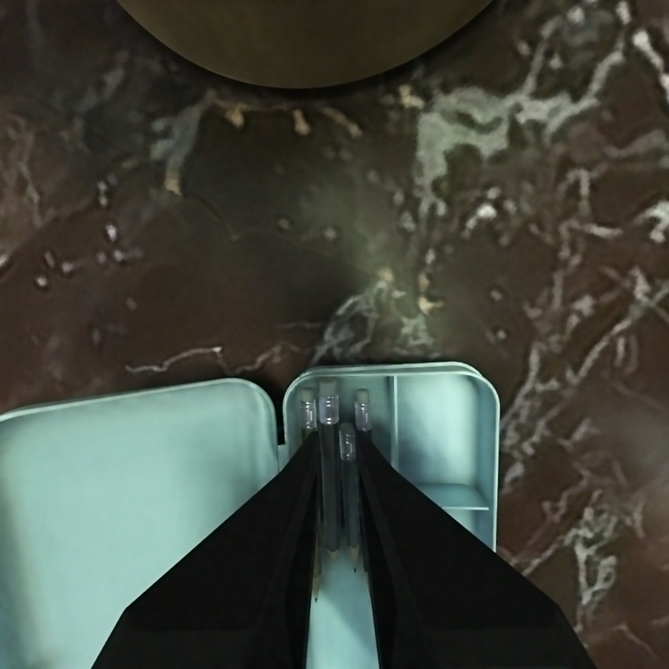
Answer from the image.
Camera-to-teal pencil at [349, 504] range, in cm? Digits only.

12.7

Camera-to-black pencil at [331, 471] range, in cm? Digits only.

11.4

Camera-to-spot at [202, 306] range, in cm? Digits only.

13.1

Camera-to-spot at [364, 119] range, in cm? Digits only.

11.4

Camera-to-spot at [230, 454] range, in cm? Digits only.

11.1

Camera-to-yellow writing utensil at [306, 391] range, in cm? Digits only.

12.2

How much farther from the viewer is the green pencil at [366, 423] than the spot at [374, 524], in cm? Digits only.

3.6

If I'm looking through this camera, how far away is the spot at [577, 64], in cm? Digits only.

10.5

